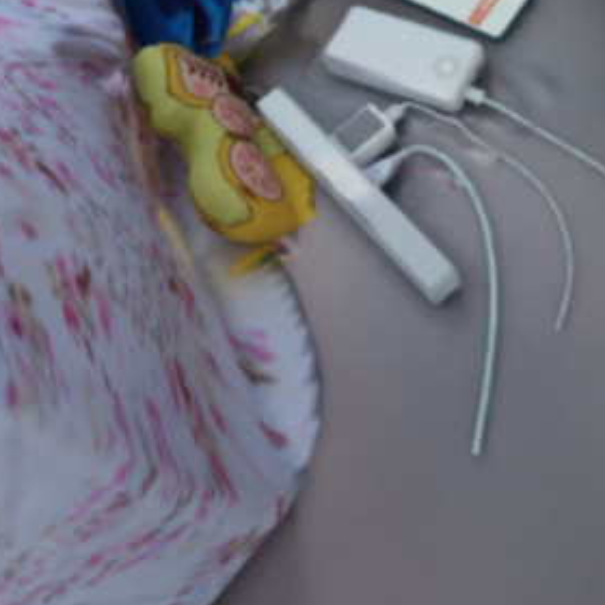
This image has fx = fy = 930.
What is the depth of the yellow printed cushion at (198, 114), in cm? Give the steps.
True size: about 21.3 cm
Edges: (151, 45), (282, 235)
Apparent size = sqrt((282 - 151)^2 + (235 - 45)^2) = 231 px
Distance = focal length * true size / apparent size = 930 * 21.3 / 231 = 85.8 cm
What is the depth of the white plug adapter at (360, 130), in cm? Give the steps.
True size: about 4.4 cm
Edges: (349, 119), (382, 151)
Apparent size = sqrt((382 - 349)^2 + (151 - 119)^2) = 46 px
Distance = focal length * true size / apparent size = 930 * 4.4 / 46 = 89.0 cm
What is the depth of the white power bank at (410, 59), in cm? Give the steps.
True size: about 15.5 cm
Edges: (333, 34), (474, 80)
Apparent size = sqrt((474 - 333)^2 + (80 - 34)^2) = 148 px
Distance = focal length * true size / apparent size = 930 * 15.5 / 148 = 97.4 cm
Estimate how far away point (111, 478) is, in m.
0.55
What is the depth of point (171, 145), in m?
0.94
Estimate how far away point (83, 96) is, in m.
0.74
